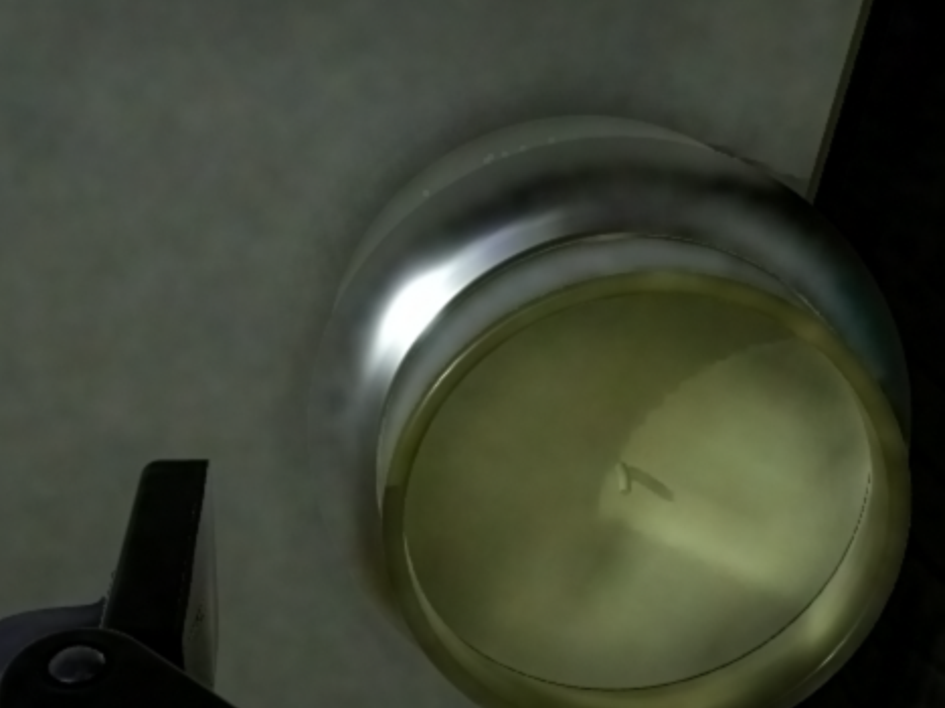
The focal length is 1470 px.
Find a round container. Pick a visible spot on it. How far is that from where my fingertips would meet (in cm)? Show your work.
Where the fingertips would meet: pixel (598, 477), depth ≈ 17.0 cm
Round container: pixel (506, 450), depth ≈ 18.3 cm
Forward = object depth - fingertip depth = 18.3 - 17.0 = 1.3 cm
Right of the fingertips ≈ -0.9 cm
Down from the fingertips ≈ -0.1 cm
Straight-line distance = sqrt(forward^2 + right^2 + down^2) = sqrt(1.3^2 + (-0.9)^2 + (-0.1)^2) = 1.6 cm
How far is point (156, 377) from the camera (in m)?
0.231
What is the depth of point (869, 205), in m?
0.386
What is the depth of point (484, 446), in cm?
18.3
